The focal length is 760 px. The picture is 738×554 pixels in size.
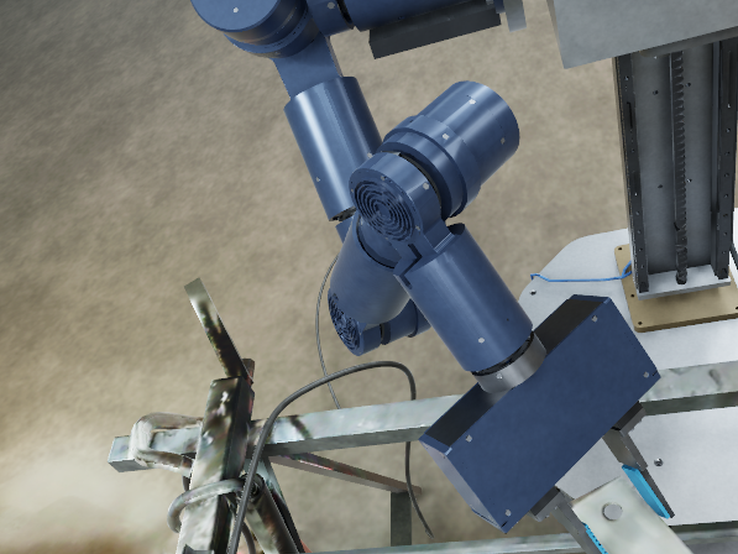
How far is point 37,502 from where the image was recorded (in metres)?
1.96

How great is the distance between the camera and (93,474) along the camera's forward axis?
6.452ft

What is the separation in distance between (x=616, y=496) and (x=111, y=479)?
163.1 centimetres

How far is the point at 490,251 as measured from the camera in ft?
6.77

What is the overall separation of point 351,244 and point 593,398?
209 mm

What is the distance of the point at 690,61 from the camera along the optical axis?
39.13 inches

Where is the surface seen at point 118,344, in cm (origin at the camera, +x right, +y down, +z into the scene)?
(-76.0, 20.4, 227.0)

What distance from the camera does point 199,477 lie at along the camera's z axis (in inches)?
30.92

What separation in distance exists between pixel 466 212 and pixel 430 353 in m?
0.49

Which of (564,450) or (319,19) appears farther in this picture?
(319,19)

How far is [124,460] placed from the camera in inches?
34.83

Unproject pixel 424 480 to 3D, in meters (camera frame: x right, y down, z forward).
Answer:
(0.120, 0.446, 1.676)

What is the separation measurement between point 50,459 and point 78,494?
0.17m

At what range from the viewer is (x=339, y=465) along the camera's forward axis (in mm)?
1131

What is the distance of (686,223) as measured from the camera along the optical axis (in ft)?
3.95

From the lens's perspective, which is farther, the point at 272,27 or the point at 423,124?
the point at 272,27

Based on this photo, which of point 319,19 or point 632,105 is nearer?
point 319,19
